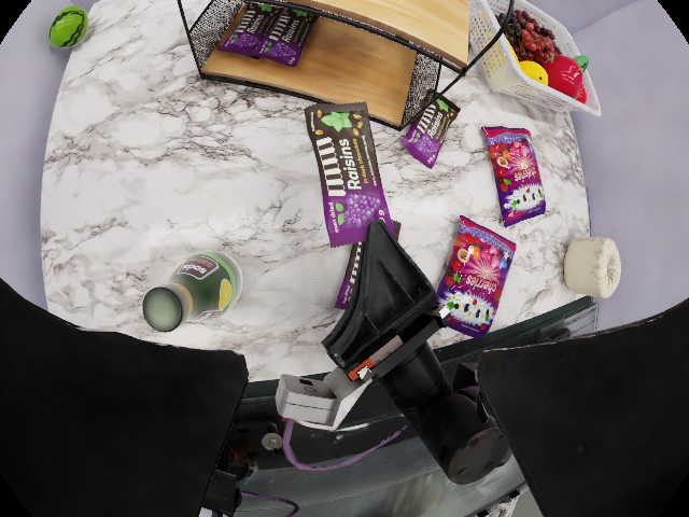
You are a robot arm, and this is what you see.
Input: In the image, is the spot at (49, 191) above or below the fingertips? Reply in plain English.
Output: The spot at (49, 191) appears above the fingertips in the image.
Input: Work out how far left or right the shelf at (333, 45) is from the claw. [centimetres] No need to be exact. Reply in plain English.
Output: Measured left/right from the fingertips, the shelf at (333, 45) sits 2 centimetres to the left.
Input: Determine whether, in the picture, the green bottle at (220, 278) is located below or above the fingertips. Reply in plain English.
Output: In the picture, the green bottle at (220, 278) is above the fingertips.
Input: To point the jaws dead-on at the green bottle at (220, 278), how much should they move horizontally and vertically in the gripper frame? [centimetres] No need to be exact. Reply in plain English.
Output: Aligning the claw with the green bottle at (220, 278) in gripper coordinates takes 11 centimetres to the left and 4 centimetres down.
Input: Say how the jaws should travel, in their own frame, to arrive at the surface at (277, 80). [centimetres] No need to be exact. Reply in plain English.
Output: In the end effector's own frame, reaching the surface at (277, 80) takes a move of 9 centimetres to the left, 16 centimetres up and 31 centimetres forward.
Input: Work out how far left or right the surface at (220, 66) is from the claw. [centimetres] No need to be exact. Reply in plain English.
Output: Measured left/right from the fingertips, the surface at (220, 66) sits 17 centimetres to the left.
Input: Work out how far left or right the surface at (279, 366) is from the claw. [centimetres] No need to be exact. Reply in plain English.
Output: Measured left/right from the fingertips, the surface at (279, 366) sits 9 centimetres to the left.
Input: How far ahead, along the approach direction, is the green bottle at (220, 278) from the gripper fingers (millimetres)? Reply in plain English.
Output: In the gripper's forward direction, the gap from the tips to the green bottle at (220, 278) measures 129 millimetres.
